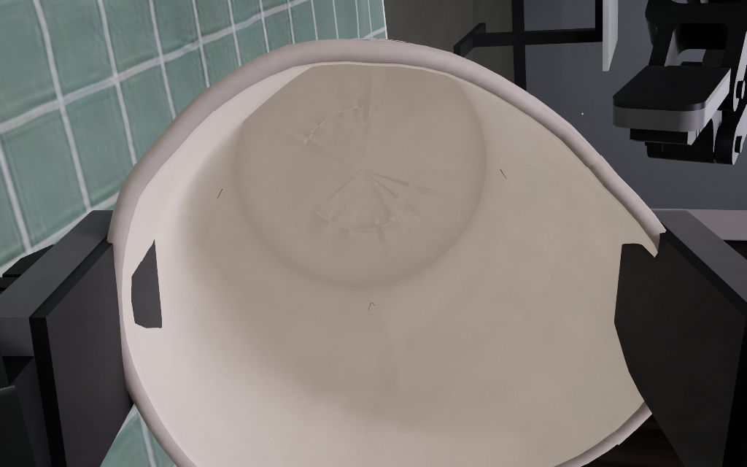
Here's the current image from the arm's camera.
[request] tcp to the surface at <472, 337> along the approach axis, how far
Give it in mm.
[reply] 27
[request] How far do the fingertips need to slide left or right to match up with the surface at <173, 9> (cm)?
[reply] 9.8 to the left
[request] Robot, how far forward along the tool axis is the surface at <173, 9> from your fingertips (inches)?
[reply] 12.0
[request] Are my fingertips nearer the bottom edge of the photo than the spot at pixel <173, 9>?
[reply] yes
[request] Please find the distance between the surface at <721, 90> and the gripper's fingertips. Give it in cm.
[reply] 13.8
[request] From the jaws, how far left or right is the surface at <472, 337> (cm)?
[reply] 1.6 to the right
